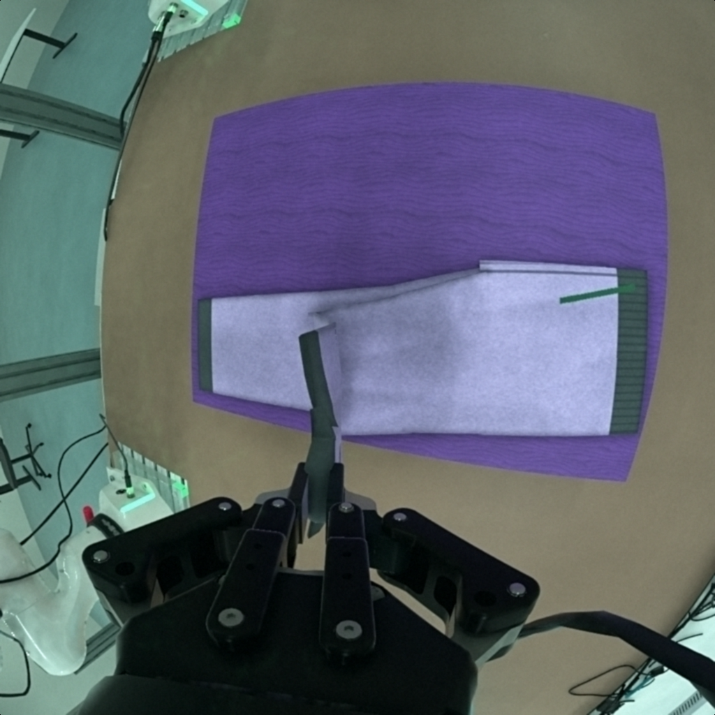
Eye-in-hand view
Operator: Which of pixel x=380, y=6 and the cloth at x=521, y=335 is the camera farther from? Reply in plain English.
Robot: For pixel x=380, y=6 versus the cloth at x=521, y=335, the deeper object is pixel x=380, y=6.
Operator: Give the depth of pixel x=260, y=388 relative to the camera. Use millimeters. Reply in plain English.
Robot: Relative to the camera, pixel x=260, y=388 sits at a depth of 355 mm.
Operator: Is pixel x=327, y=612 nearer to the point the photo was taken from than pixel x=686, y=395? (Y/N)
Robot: Y.
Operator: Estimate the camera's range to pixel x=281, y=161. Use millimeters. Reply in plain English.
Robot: The camera is separated from pixel x=281, y=161 by 316 mm.
